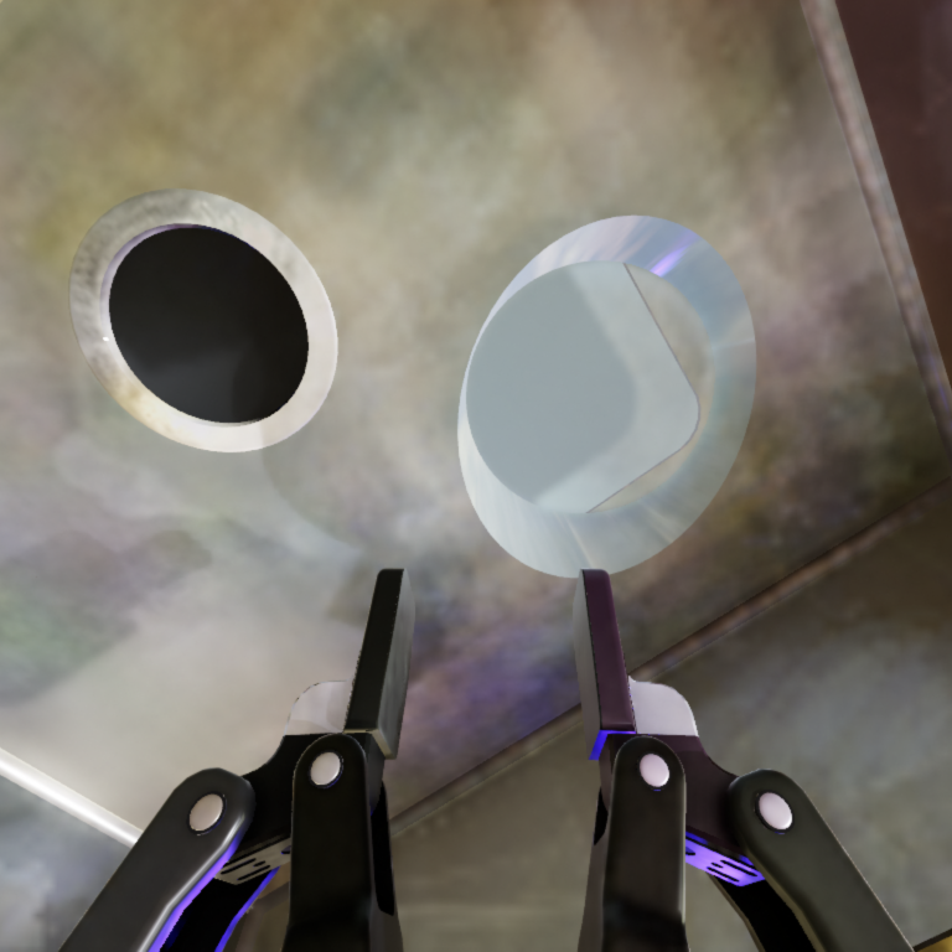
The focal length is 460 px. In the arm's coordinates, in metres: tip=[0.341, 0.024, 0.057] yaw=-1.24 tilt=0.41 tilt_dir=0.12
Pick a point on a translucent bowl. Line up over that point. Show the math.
Translucent bowl: at (570, 429)
Going straight down, the gripper lands at: (479, 469)
Gap right in the picture: about 0.045 m
Gap up in the picture: about 0.013 m
Picture right, in the arm's axes = (cos(yaw), sin(yaw)) = (cos(-1.24), sin(-1.24)) = (0.325, -0.946)
Picture up, in the arm's axes = (-sin(yaw), cos(yaw)) = (0.946, 0.325)
Move = gap right * picture right + gap up * picture up = 0.045 * (0.325, -0.946) + 0.013 * (0.946, 0.325) = (0.027, -0.038) m
Goal = tip + move = (0.341, 0.024) + (0.027, -0.038) = (0.368, -0.014) m
Distance to move = sqrt(0.027^2 + (-0.038)^2) = 0.047 m
Lined up to begin with (within 0.02 m)? 0.047 >= 0.02, so no
